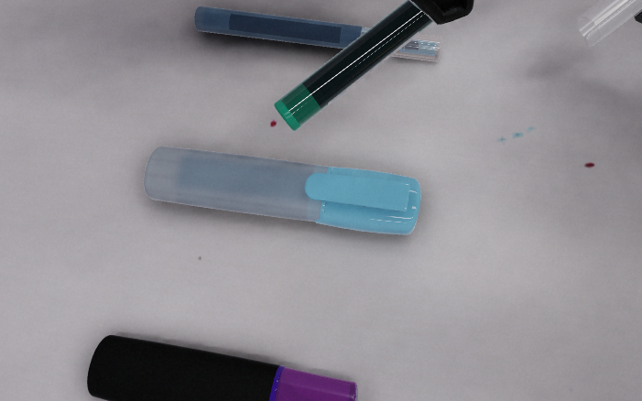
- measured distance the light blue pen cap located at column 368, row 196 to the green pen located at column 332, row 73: 0.064 metres
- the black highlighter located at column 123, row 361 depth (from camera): 0.216 metres
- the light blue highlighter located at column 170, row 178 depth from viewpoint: 0.237 metres
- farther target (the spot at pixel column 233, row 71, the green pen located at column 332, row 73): The spot at pixel column 233, row 71
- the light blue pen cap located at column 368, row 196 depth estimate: 0.224 metres
